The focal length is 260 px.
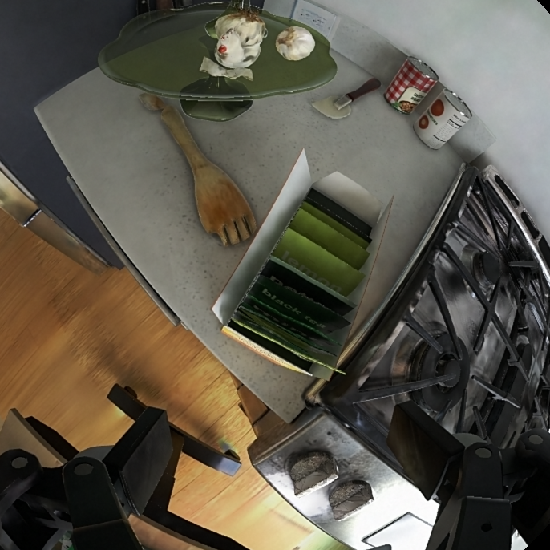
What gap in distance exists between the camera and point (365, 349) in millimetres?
264

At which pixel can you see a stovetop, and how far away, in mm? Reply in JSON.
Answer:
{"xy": [361, 366], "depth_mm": 249}

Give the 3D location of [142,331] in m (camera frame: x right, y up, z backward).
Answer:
(-0.588, -0.256, -1.059)

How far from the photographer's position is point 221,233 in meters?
0.285

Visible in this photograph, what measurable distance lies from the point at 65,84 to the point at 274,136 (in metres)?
0.437

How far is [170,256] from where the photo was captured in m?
0.276

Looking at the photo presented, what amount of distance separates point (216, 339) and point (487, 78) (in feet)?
2.177

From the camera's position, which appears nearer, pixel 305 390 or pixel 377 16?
pixel 305 390

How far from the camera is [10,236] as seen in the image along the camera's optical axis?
0.966m

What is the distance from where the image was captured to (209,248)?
28.8 cm

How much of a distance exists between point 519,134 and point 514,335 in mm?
402

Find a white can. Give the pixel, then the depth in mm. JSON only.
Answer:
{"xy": [427, 131], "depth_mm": 406}

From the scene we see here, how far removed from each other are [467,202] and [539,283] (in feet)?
1.008

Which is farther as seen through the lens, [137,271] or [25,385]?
[25,385]

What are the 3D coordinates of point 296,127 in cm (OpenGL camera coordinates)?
(3.5, 22.5, -36.3)

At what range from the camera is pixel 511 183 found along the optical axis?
41.1cm

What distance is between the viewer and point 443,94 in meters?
0.334

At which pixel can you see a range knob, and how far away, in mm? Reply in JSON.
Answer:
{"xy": [342, 501], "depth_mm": 222}

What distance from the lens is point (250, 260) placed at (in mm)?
159

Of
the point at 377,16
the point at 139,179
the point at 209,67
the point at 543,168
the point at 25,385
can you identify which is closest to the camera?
the point at 209,67

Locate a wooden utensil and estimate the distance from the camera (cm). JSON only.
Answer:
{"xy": [223, 193], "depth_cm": 29.7}
